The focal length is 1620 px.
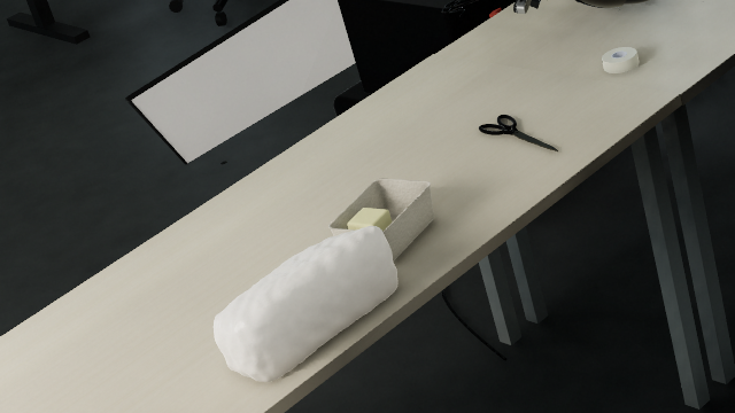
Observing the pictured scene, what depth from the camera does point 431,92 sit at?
11.487ft

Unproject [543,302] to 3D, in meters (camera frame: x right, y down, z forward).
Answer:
(0.433, 0.236, 3.990)

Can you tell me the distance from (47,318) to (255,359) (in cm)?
59.8

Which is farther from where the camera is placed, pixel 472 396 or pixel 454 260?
pixel 472 396

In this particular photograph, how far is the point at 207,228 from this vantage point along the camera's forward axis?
3.215m

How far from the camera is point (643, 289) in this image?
13.132 feet

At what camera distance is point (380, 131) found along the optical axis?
339.7 cm

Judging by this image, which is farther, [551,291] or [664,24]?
[551,291]

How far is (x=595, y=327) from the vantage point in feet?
12.843

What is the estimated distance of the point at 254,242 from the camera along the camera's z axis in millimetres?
3112

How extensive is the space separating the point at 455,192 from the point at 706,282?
705 mm

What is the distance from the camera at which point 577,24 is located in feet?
11.880

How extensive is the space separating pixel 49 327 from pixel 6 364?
0.118 m

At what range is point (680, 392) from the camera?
11.830ft

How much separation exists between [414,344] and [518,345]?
27.9 centimetres

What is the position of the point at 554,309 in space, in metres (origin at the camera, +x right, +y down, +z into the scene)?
(0.464, 0.255, 4.031)

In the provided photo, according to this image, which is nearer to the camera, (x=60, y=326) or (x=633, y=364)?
(x=60, y=326)
